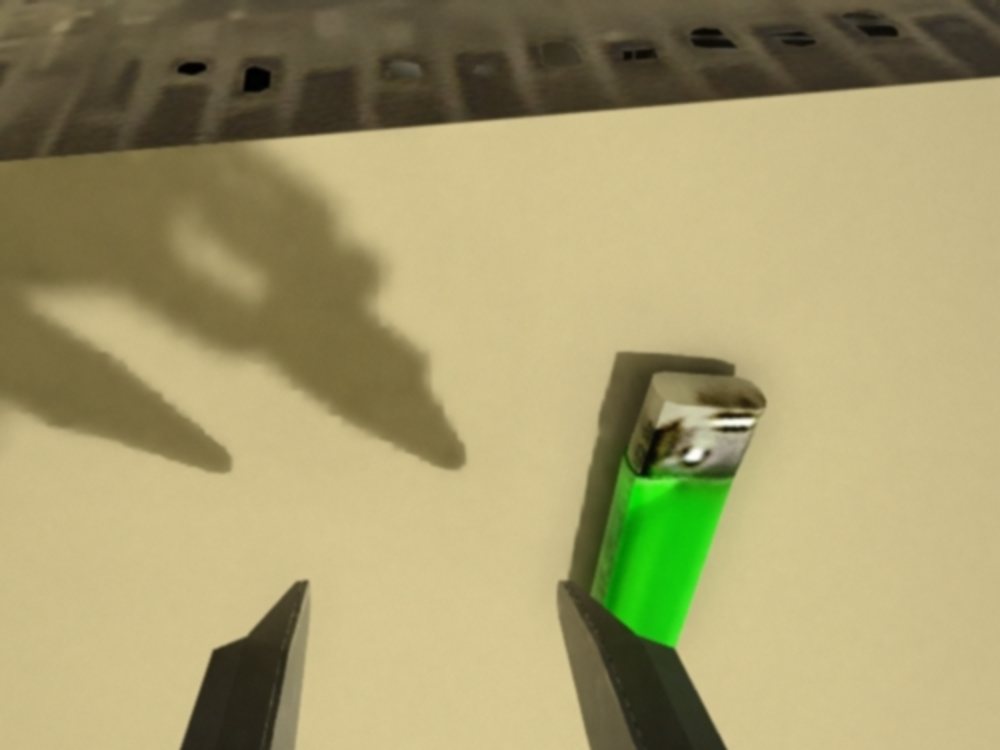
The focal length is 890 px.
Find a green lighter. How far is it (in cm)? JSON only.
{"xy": [634, 581], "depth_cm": 20.5}
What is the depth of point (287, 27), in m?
0.185
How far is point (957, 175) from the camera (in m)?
0.157
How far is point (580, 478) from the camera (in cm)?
20.1
